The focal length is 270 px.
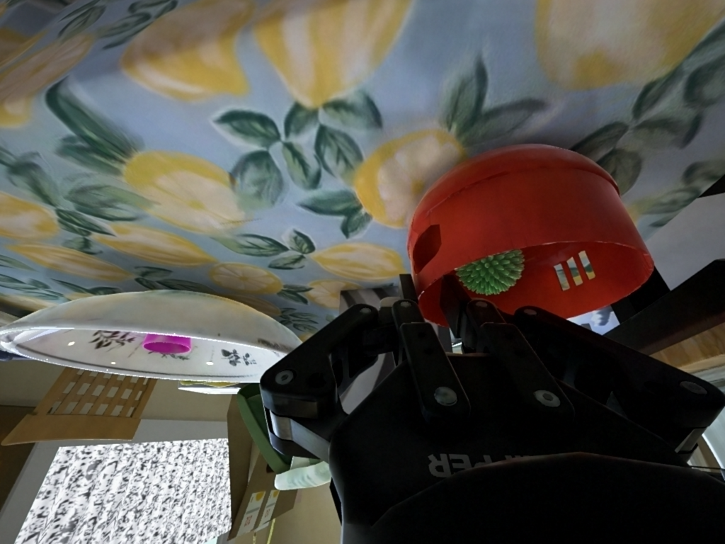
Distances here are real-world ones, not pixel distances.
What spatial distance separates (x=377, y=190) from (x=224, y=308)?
0.202 metres

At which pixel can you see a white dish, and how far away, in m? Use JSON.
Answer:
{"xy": [116, 346], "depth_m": 0.398}

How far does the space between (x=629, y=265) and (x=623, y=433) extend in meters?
0.122

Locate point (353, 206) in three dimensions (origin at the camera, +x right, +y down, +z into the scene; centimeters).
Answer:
(-0.6, -4.7, 19.5)

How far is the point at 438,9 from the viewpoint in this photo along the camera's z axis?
0.103m

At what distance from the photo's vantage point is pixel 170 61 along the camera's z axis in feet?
0.397

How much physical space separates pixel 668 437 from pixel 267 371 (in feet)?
0.369

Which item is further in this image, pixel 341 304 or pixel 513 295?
pixel 341 304

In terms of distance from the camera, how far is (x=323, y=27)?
0.108 metres

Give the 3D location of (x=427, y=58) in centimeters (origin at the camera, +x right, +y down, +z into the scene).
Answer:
(2.8, -9.1, 11.6)

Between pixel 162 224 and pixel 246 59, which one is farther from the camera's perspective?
pixel 162 224

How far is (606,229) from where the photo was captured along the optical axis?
0.112 m

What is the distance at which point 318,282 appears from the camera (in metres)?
0.300

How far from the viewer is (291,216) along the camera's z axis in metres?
0.206

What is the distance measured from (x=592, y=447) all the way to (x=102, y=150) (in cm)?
25.1

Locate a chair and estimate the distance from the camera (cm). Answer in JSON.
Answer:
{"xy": [91, 423], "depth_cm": 107.2}

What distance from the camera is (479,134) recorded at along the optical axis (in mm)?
146

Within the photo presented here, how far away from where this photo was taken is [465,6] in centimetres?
10.2

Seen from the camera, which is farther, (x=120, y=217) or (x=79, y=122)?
(x=120, y=217)
